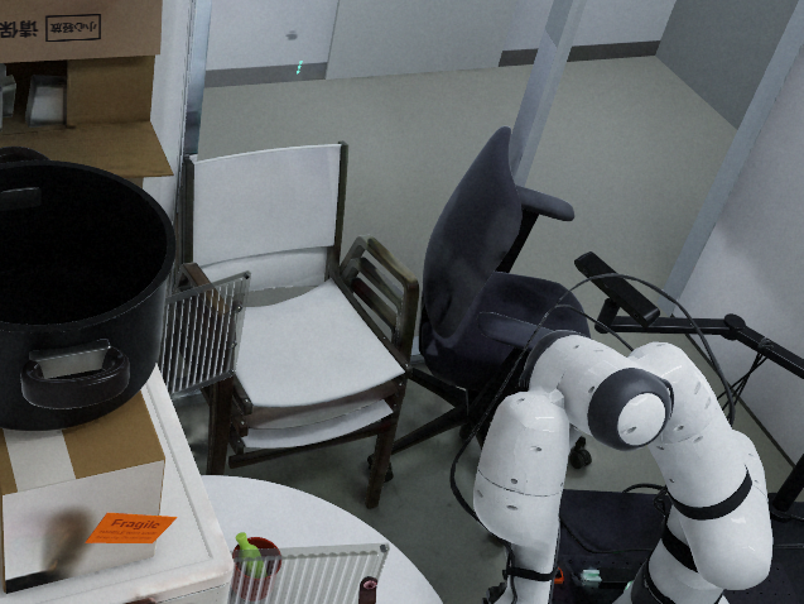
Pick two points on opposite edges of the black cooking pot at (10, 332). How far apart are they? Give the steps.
Actual size ≈ 26.8 cm
Edge pixels: (8, 429), (52, 160)
Apparent size = √((52 - 8)² + (429 - 160)²) = 273 px
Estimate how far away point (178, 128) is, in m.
2.627
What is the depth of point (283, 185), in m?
2.844
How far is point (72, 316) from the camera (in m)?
1.105
